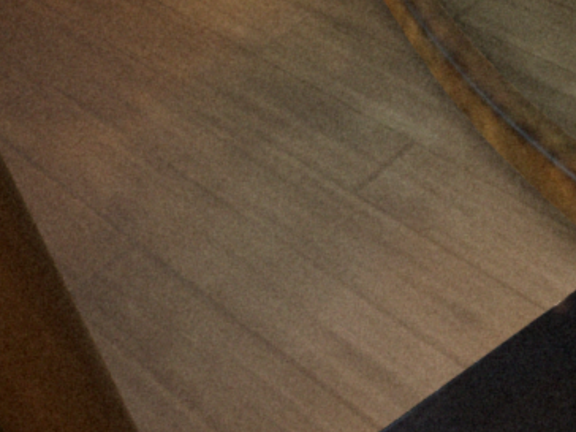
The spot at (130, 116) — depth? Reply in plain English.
The spot at (130, 116) appears at a camera distance of 76.2 centimeters.
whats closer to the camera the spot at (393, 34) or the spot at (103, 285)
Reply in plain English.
Comparing how far the spot at (393, 34) and the spot at (103, 285) are from the camera, the nearer is the spot at (103, 285).
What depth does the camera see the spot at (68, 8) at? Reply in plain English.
The distance from the camera to the spot at (68, 8) is 86.6 centimeters.
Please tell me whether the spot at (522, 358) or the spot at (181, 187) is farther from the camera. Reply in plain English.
Of the spot at (522, 358) and the spot at (181, 187), the more remote from the camera is the spot at (181, 187).
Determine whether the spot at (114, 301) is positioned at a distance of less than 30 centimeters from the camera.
No.
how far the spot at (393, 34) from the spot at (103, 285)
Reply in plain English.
In the real scene, the spot at (393, 34) and the spot at (103, 285) are separated by 28.3 centimeters, point to point.
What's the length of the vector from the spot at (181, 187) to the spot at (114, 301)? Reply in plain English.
The segment joining the spot at (181, 187) and the spot at (114, 301) has a length of 9.6 centimeters.
